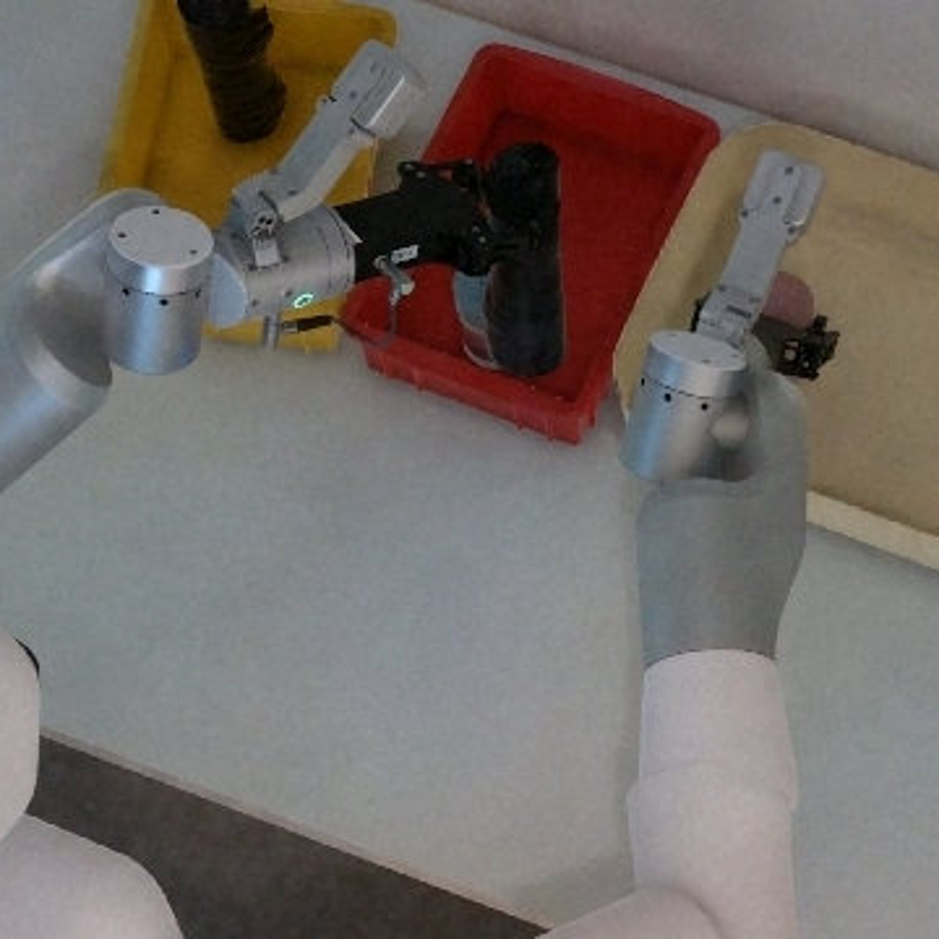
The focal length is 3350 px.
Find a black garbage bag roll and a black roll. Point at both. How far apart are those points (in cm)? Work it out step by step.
Black garbage bag roll: pixel (525, 327), depth ≈ 211.2 cm
Black roll: pixel (225, 53), depth ≈ 224.2 cm
Offset in the image plane ≈ 27.9 cm
Depth offset = 224.2 − 211.2 = 13.0 cm
Distance = √(offset in the image plane² + depth offset²) = √(27.9² + 13.0²) = 30.8 cm
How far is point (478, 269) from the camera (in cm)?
200.7
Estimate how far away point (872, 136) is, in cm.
234.1
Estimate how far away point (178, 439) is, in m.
2.274
